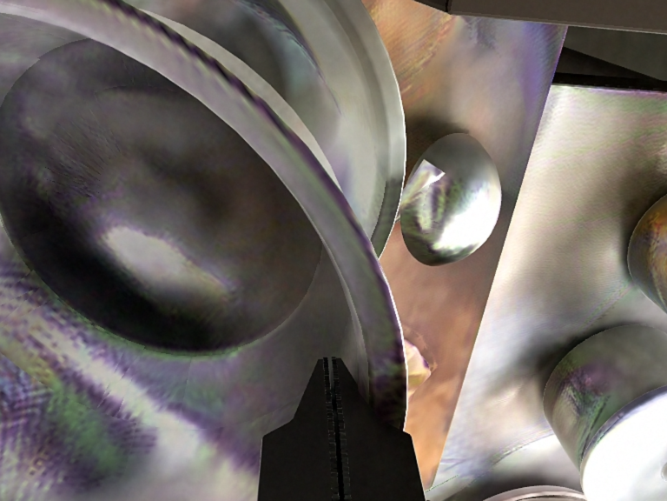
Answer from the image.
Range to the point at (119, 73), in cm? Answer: Approx. 16.6cm.
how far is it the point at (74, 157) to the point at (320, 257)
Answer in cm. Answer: Approx. 8.3cm.
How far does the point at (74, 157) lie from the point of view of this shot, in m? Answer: Approx. 0.186m.
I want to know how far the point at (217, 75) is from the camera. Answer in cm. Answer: Approx. 9.0cm.
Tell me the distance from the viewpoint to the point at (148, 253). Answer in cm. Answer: Approx. 20.1cm.
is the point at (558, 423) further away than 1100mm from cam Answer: No.
